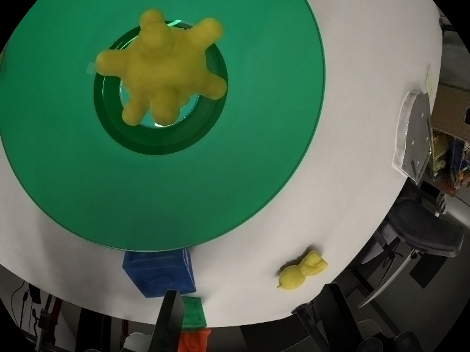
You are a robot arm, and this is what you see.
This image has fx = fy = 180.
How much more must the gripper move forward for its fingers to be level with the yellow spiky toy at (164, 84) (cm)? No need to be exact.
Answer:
around 2 cm
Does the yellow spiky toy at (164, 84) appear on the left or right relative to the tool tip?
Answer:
left
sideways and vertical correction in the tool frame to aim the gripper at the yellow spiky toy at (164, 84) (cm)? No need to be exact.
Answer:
left by 4 cm; up by 10 cm
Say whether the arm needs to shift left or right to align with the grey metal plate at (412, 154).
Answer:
right
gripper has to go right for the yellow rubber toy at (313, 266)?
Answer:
yep
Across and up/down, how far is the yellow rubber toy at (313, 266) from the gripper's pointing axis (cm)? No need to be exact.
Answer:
right by 11 cm; down by 13 cm
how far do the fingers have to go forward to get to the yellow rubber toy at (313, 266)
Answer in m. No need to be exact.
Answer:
around 0.12 m
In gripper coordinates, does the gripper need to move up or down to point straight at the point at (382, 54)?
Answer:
up
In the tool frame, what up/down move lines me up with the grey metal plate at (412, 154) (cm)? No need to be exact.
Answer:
up by 4 cm
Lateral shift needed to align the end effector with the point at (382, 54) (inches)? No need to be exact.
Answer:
right by 8 in
